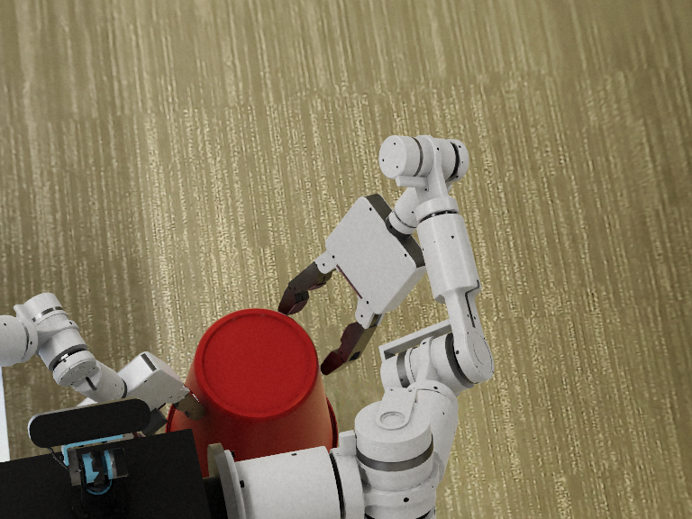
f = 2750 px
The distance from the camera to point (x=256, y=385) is 4.42 m.
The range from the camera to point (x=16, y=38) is 5.23 m.
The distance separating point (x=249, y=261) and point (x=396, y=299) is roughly 0.75 m.
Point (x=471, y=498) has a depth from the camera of 4.85 m.
